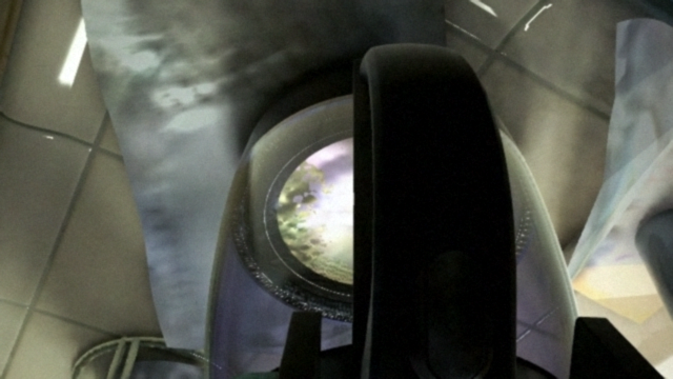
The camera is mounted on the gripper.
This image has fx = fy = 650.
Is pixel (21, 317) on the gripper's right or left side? Left.
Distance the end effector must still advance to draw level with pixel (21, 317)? 265 mm.
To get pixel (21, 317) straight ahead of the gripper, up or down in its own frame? Down.
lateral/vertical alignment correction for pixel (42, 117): Left by 182 mm, up by 37 mm.
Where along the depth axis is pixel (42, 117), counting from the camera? 341 mm.
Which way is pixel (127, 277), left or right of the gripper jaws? Left.
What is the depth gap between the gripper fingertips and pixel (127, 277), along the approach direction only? 247 mm.
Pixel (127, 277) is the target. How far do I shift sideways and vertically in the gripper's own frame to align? Left by 165 mm, down by 73 mm.
